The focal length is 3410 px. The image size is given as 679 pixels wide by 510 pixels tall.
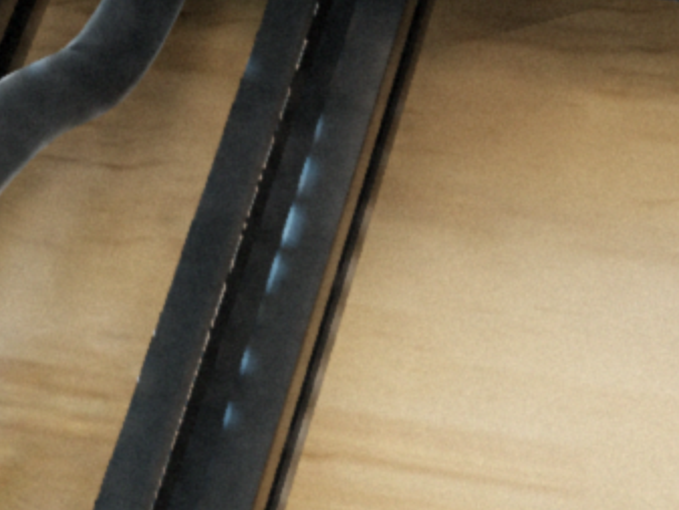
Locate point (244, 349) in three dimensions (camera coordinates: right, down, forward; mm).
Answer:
(-13, 13, 452)

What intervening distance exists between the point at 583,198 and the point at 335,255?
0.05m

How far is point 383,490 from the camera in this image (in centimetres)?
45.4

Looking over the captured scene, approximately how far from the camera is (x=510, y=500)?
452 millimetres

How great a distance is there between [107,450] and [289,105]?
0.191 ft

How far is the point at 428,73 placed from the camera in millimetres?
509

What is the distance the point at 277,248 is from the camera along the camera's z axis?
46.5 centimetres

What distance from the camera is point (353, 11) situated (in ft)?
1.63

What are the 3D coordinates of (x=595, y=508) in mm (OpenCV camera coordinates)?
(34, 34, 451)

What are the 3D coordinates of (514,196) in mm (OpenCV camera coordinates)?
(25, -8, 491)

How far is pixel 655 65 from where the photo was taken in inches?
20.07

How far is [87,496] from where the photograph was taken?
0.45 metres

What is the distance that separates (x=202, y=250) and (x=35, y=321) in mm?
32

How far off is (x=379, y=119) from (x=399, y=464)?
0.05m

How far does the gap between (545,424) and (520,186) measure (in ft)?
0.15

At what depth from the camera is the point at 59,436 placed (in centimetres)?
46.1

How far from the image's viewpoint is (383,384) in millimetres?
467
